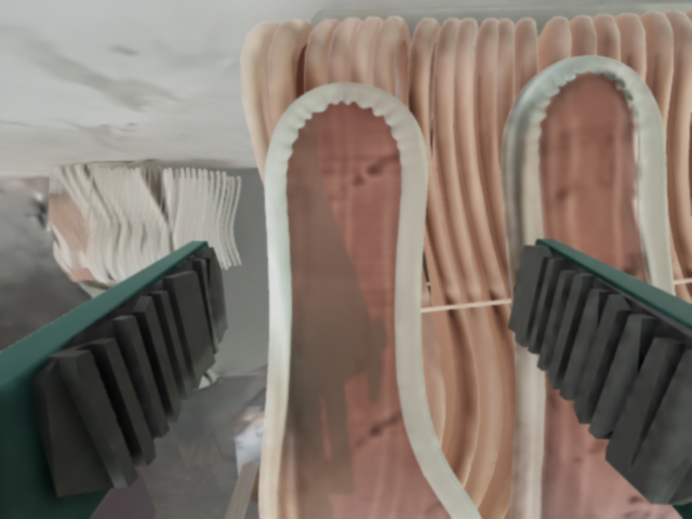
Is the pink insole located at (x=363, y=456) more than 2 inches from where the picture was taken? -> Yep
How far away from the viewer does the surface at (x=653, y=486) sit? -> 1.6 inches
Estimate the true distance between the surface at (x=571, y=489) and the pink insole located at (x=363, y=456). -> 2.8 inches
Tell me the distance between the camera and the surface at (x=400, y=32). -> 4.7 inches
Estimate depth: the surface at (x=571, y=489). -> 4.2 inches
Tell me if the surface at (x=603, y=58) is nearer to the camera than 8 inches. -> Yep
